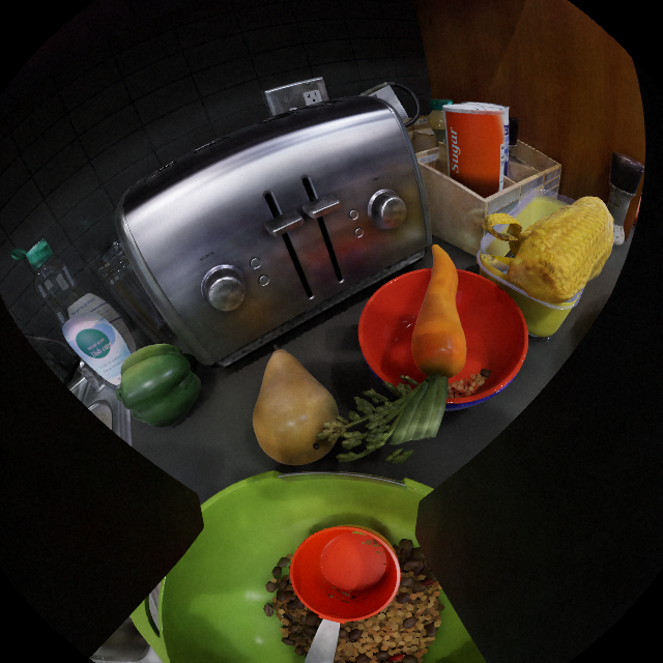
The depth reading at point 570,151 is 29.2 centimeters.
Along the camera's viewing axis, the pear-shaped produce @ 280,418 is 17.6 centimeters out.
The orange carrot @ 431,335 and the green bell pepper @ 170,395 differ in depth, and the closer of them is the orange carrot.
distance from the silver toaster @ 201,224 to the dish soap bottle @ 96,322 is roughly 19.0 centimeters
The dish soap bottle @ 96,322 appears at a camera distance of 24.3 centimeters.
